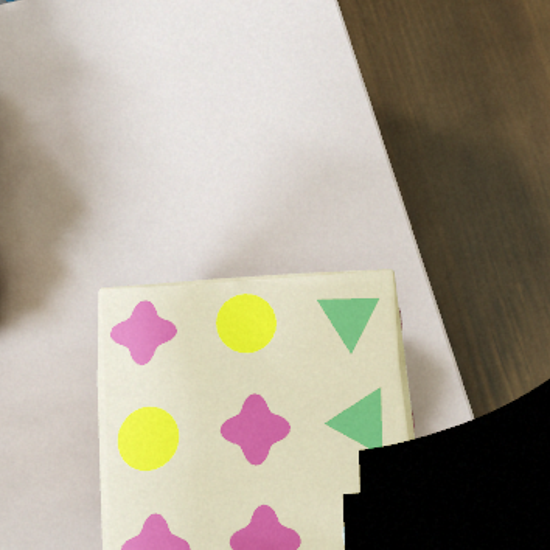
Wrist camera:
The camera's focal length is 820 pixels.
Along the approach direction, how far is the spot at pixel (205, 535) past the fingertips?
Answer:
0.9 cm.
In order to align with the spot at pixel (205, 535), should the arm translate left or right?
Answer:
Left.
